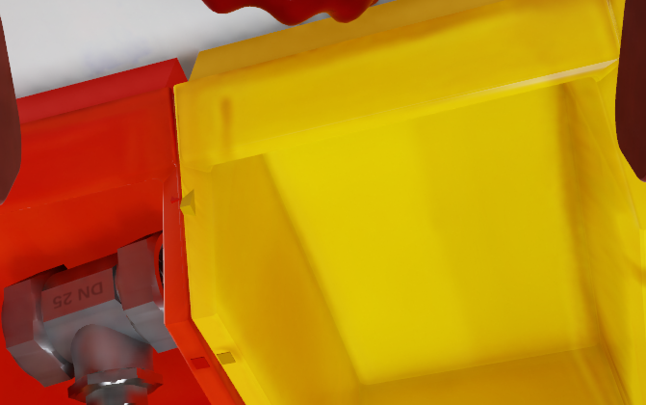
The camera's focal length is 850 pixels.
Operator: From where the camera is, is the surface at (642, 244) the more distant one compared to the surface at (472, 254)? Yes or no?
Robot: no
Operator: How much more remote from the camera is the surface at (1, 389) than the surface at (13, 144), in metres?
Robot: I'd say 0.180 meters.
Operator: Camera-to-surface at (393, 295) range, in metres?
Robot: Looks like 0.321 meters.
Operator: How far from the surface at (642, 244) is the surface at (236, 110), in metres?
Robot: It's about 0.113 meters.
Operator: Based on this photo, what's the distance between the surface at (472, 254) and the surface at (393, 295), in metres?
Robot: I get 0.035 meters.
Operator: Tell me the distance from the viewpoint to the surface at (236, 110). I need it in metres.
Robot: Depth: 0.240 meters.
